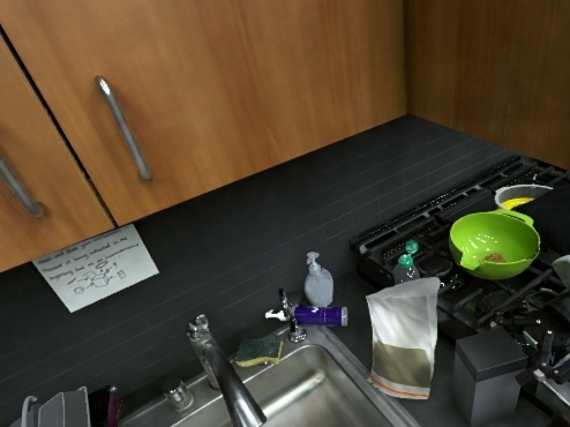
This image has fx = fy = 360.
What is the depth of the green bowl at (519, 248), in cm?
77.3
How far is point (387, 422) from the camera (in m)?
0.71
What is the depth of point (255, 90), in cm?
44.2
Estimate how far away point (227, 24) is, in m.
0.40
